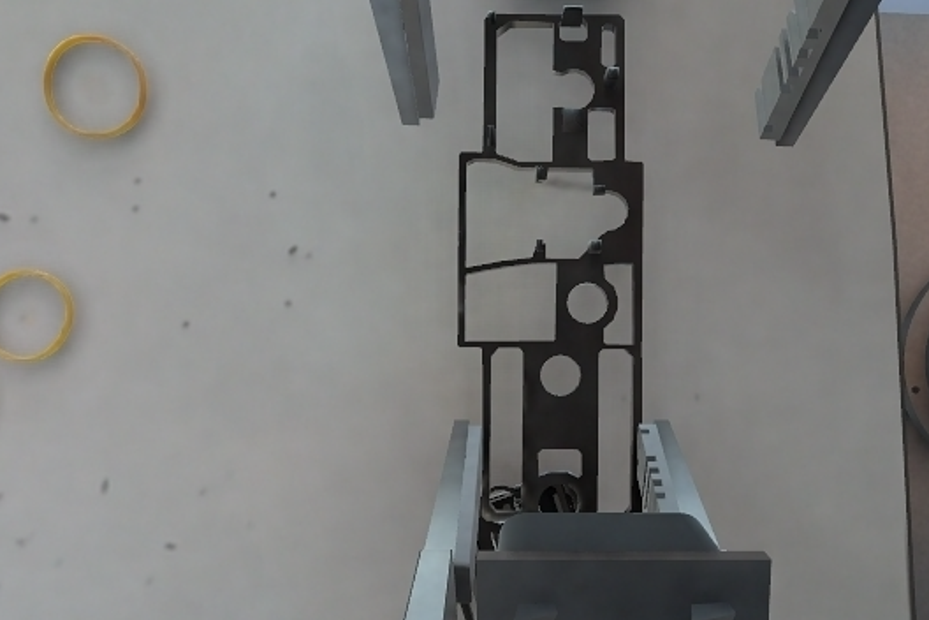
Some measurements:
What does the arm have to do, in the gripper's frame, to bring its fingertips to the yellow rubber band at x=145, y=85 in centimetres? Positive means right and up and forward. -12.6, 6.5, 9.5
